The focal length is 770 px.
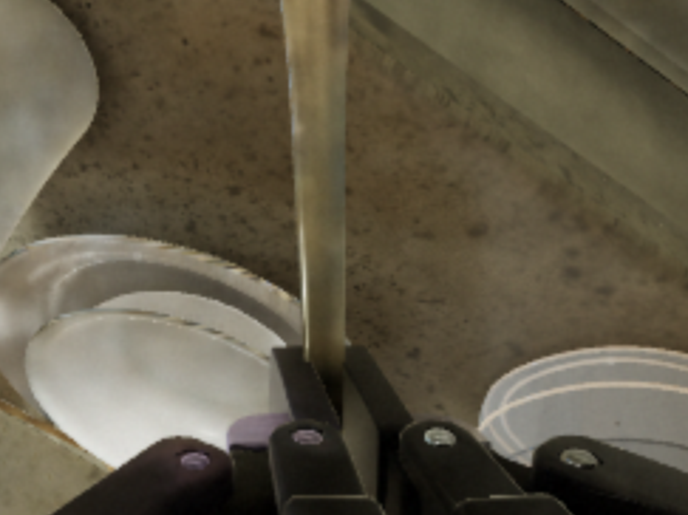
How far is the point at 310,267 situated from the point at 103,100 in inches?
8.08

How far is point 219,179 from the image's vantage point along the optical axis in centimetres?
34.8

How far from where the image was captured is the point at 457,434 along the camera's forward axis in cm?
13.0

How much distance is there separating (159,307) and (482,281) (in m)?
0.146

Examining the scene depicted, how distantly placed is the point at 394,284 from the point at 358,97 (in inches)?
4.20

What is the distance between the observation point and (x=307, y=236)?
0.517 feet

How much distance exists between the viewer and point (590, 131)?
378 millimetres

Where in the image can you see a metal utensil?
(318, 49)

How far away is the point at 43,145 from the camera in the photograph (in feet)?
0.908

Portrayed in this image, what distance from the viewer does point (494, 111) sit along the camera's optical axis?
32.5 cm

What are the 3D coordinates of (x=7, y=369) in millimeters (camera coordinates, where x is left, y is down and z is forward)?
(203, 69, 439)

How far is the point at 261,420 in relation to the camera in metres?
0.139

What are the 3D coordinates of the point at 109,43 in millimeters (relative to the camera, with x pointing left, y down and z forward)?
(97, -89, 301)

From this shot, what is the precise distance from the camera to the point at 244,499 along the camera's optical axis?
0.381 feet

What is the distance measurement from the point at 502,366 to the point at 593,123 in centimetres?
12.2
